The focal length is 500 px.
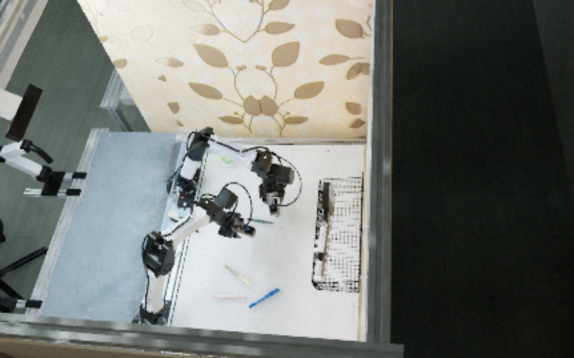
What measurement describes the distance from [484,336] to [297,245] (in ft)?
3.789

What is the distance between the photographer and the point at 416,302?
2595 mm

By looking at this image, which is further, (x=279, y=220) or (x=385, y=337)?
(x=279, y=220)

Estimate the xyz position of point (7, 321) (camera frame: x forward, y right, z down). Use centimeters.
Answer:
(72.5, -41.1, 20.9)

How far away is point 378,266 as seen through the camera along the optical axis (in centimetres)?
70.9

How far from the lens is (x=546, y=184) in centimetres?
287.4

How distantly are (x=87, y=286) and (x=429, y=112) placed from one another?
227.2cm

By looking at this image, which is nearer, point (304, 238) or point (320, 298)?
point (320, 298)

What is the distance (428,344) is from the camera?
2.480 meters

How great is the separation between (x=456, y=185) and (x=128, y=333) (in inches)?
100.17

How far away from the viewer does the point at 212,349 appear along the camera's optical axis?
663 mm

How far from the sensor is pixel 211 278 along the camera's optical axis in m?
1.974

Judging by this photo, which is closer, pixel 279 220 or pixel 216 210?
pixel 216 210

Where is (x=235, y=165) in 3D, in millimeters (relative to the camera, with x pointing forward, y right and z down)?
(2247, -232, -58)

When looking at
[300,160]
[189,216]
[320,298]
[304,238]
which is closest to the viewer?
[189,216]

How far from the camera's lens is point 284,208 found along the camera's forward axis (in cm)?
210.7

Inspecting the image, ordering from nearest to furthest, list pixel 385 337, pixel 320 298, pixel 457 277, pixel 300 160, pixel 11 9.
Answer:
pixel 385 337 → pixel 11 9 → pixel 320 298 → pixel 300 160 → pixel 457 277

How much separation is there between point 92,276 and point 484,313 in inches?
73.87

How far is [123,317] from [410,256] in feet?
5.062

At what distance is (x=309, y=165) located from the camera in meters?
2.206

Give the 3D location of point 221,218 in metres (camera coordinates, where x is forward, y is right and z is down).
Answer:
(1.828, -0.238, 0.147)

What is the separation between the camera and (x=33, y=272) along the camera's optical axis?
2.936 metres

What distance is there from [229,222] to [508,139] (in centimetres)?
199.2
